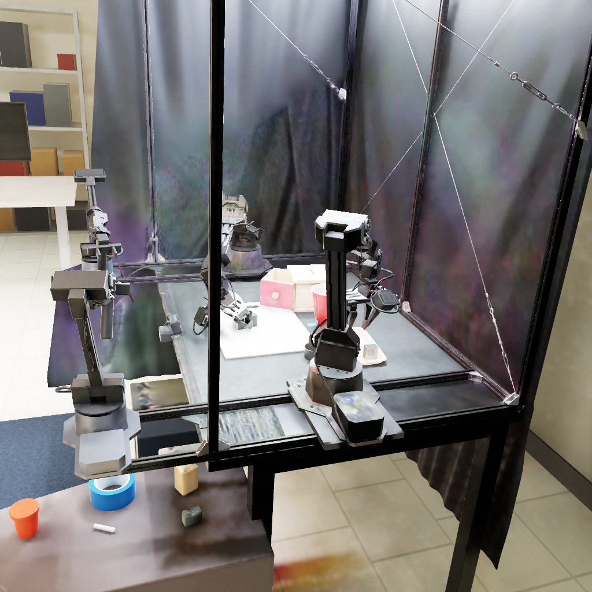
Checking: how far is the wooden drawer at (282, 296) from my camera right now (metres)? 1.86 m
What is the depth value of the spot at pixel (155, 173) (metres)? 2.10 m
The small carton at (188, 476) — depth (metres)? 1.33 m
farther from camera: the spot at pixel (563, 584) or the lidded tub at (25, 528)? The spot at pixel (563, 584)
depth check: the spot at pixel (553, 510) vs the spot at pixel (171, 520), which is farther The spot at pixel (553, 510)
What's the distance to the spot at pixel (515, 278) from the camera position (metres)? 1.40 m
